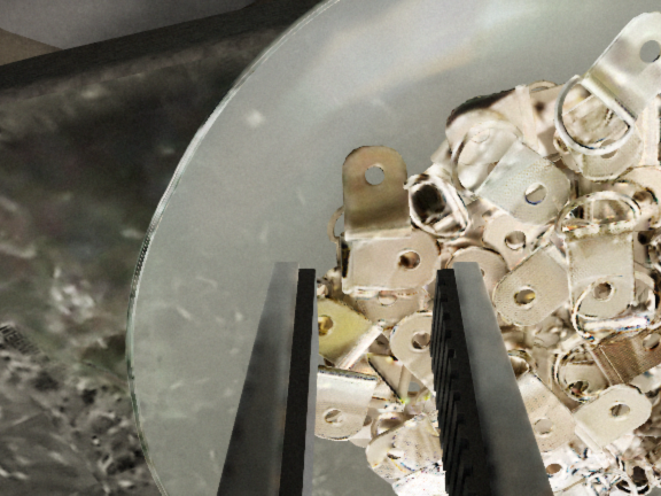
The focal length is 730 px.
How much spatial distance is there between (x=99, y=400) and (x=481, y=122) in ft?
0.400

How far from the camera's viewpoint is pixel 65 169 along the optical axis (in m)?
0.169

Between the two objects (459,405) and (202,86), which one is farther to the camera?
(202,86)

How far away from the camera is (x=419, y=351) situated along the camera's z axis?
0.167 metres

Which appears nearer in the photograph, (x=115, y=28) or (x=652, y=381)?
(x=652, y=381)

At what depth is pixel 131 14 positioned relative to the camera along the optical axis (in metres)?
0.826

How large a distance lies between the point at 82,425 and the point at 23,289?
4.2 centimetres

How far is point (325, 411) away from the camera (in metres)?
0.174

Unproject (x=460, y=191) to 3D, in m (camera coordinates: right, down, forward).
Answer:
(0.028, -0.012, 0.154)

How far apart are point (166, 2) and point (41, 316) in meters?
0.711

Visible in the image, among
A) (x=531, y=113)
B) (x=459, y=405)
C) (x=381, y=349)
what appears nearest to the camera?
(x=459, y=405)

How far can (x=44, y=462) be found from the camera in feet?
0.661

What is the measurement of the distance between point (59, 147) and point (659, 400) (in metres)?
0.157

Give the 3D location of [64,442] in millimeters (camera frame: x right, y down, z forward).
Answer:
(-72, 53, 199)

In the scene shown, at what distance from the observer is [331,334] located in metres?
0.167

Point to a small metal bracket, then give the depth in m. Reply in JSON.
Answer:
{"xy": [591, 417], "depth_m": 0.172}

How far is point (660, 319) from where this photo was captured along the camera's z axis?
0.162 metres

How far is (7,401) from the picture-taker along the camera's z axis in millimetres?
194
